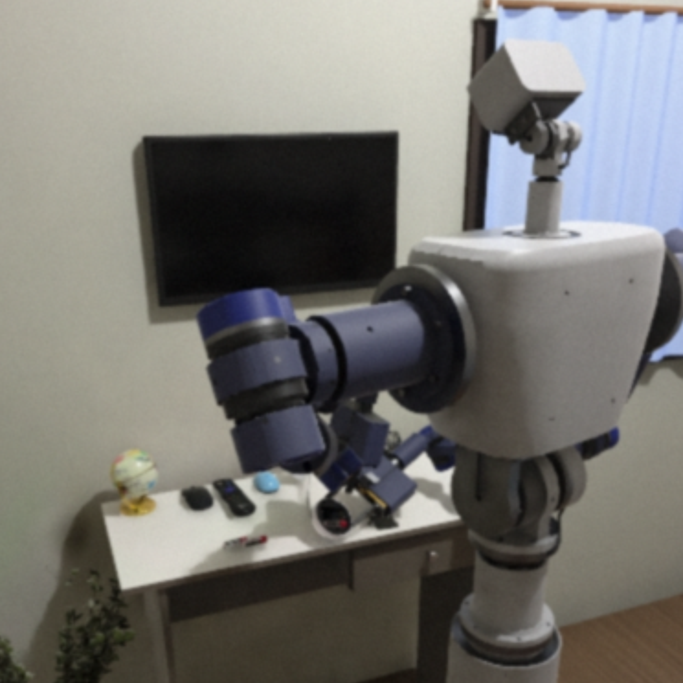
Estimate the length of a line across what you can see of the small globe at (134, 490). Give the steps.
Physical size ≈ 14.6 cm
Endpoints: (134, 449), (134, 515)
Apparent size = 515 - 449 = 66 px
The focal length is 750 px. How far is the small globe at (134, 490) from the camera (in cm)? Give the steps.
Distance from the camera = focal length * physical size / apparent size = 750 * 14.6 / 66 = 165.9 cm
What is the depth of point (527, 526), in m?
1.016
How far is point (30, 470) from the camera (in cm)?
166.2
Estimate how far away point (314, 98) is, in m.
1.598
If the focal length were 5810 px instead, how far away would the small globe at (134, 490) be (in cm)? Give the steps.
Distance from the camera = focal length * physical size / apparent size = 5810 * 14.6 / 66 = 1285.2 cm
